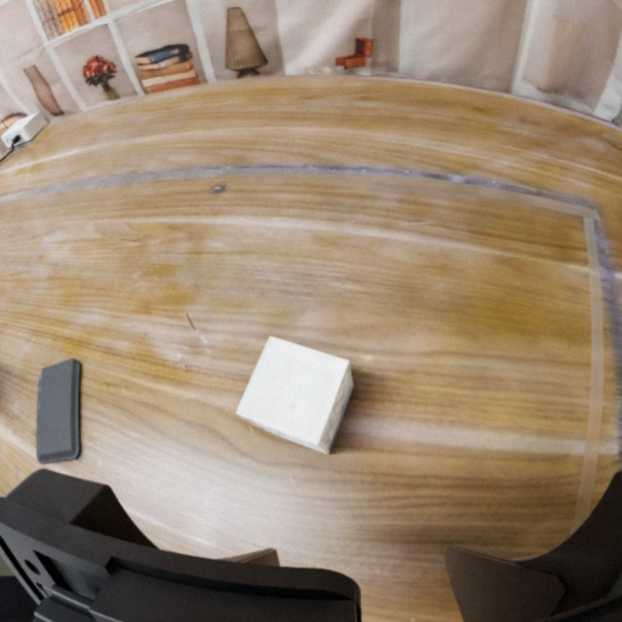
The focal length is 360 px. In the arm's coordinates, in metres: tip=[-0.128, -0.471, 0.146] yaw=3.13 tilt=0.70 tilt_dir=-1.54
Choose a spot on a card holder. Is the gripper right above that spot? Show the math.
Card holder: pixel (51, 420)
Spot straight below the gripper: (365, 534)
Error right in the image ~ -0.288 m
Error up in the image ~ 0.066 m
Image right, in the arm's axes = (cos(yaw), sin(yaw)) = (cos(3.13), sin(3.13)) = (-1.000, 0.012)
Image up, in the arm's axes = (-sin(yaw), cos(yaw)) = (-0.012, -1.000)
Move = error right * image right + error up * image up = -0.288 * (-1.000, 0.012) + 0.066 * (-0.012, -1.000) = (0.287, -0.069) m
Target = tip + move = (-0.128, -0.471) + (0.287, -0.069) = (0.159, -0.540) m
Length of the move = sqrt(0.287**2 + (-0.069)**2) = 0.295 m
Lined up (within 0.02 m)? 0.295 >= 0.02, so no
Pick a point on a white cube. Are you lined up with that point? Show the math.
White cube: pixel (290, 385)
Spot straight below the gripper: (365, 534)
Error right in the image ~ -0.040 m
Error up in the image ~ 0.093 m
Image right, in the arm's axes = (cos(yaw), sin(yaw)) = (cos(3.13), sin(3.13)) = (-1.000, 0.012)
Image up, in the arm's axes = (-sin(yaw), cos(yaw)) = (-0.012, -1.000)
Move = error right * image right + error up * image up = -0.040 * (-1.000, 0.012) + 0.093 * (-0.012, -1.000) = (0.039, -0.093) m
Target = tip + move = (-0.128, -0.471) + (0.039, -0.093) = (-0.089, -0.564) m
Length of the move = sqrt(0.039**2 + (-0.093)**2) = 0.101 m
Lined up (within 0.02 m)? 0.101 >= 0.02, so no
